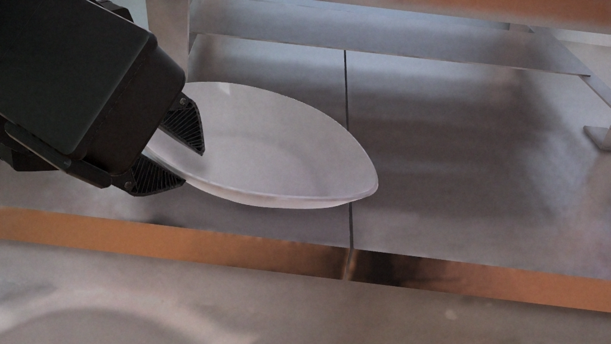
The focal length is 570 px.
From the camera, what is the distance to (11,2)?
0.179m

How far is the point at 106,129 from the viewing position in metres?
0.162

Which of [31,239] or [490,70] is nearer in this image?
[31,239]

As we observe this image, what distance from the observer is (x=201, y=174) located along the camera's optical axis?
422mm

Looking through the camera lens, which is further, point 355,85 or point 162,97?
point 355,85

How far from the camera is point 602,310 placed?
1.309 ft

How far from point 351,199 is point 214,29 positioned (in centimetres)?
28.6

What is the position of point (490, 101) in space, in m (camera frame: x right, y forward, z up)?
(0.196, 0.605, 0.074)

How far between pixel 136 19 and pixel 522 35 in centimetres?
46.1

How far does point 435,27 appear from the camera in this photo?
0.663 metres

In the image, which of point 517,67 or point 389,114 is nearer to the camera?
point 389,114

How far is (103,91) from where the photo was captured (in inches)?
6.28

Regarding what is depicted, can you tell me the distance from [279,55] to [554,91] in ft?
1.034

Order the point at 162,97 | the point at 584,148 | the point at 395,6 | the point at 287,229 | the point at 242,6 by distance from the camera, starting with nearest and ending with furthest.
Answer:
the point at 162,97 → the point at 287,229 → the point at 395,6 → the point at 584,148 → the point at 242,6

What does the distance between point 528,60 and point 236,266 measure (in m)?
0.403

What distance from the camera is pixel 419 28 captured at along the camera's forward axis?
652 mm

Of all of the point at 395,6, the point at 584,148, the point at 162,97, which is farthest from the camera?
the point at 584,148

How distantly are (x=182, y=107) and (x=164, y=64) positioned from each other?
180 millimetres

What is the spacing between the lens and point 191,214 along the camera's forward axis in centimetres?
38.8

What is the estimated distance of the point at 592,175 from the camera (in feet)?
1.639

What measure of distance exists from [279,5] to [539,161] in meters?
0.339

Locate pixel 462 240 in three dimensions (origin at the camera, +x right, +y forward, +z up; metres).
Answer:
(0.110, 0.399, -0.048)

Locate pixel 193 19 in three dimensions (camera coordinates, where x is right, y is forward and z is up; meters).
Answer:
(-0.116, 0.589, 0.157)
